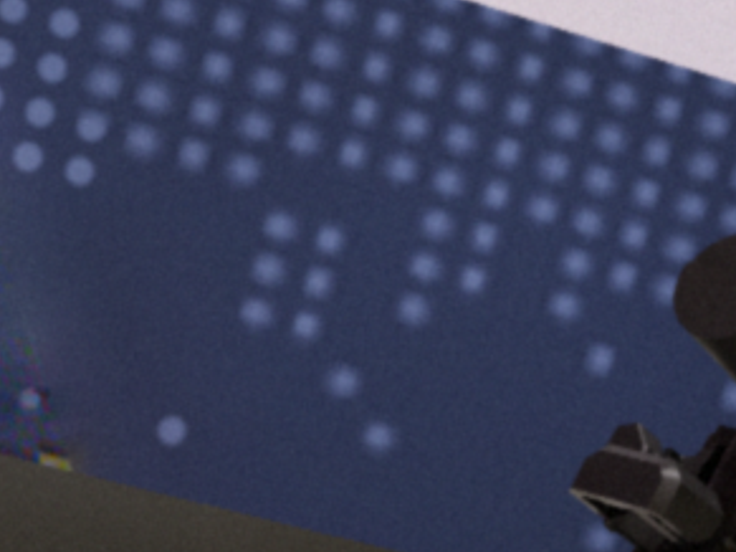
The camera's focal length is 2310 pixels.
Say the depth of pixel (732, 370). In meters, please. 1.071
From the camera, how far is pixel (631, 477) in meters? 1.041
Looking at this photo, what's the depth of pixel (638, 497) in meters? 1.031
How far off is pixel (704, 305) from whoever took this picture in meters? 1.058
